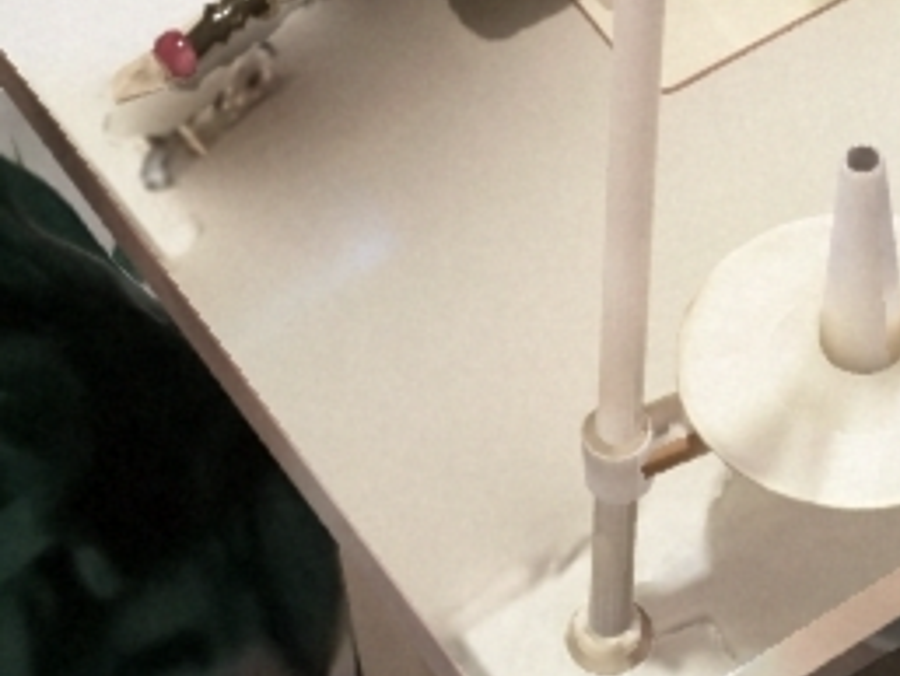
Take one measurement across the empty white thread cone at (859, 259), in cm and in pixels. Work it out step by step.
Real size ≈ 2.4 cm
Endpoints: (826, 259), (895, 259)
Size in pixels = 895 - 826 = 69 px
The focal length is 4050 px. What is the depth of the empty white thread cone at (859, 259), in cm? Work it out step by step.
Depth = focal length · real size / size in pixels = 4050 · 2.4 / 69 = 140.9 cm
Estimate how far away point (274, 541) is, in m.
2.301
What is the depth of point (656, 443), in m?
1.450
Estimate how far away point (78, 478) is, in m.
2.260
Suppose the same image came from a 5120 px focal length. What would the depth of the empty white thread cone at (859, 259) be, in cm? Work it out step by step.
Depth = focal length · real size / size in pixels = 5120 · 2.4 / 69 = 178.1 cm
